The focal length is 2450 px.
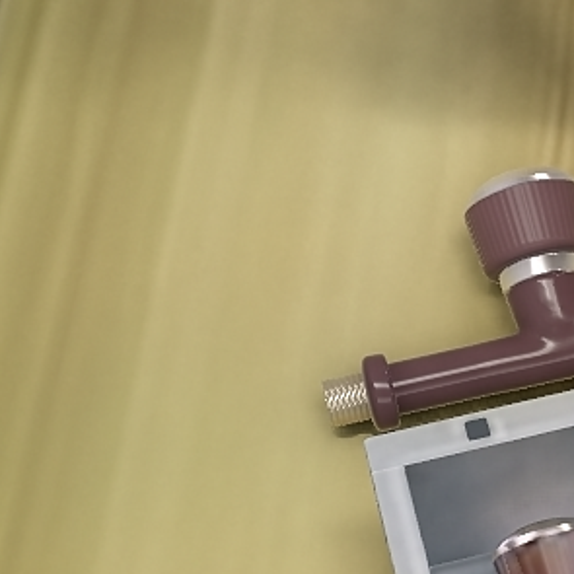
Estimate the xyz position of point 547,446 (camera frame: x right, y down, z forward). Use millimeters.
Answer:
(75, 46, 705)

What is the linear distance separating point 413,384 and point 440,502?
0.199ft

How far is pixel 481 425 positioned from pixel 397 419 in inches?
3.06

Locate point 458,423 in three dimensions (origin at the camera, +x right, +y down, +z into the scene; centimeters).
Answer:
(4.9, 3.9, 70.1)

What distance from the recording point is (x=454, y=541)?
0.750 meters

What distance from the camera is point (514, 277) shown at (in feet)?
2.564

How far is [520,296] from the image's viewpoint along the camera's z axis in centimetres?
78.0

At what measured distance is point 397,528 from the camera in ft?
2.257

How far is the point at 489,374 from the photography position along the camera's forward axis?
30.49 inches

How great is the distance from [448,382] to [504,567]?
0.230ft

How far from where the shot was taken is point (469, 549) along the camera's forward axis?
2.484 ft

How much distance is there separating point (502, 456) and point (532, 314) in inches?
3.34

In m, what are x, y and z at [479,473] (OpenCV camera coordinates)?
(0.056, 0.054, 0.712)

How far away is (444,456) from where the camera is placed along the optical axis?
697mm

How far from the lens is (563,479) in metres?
0.726

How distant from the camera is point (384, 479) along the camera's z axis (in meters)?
0.696
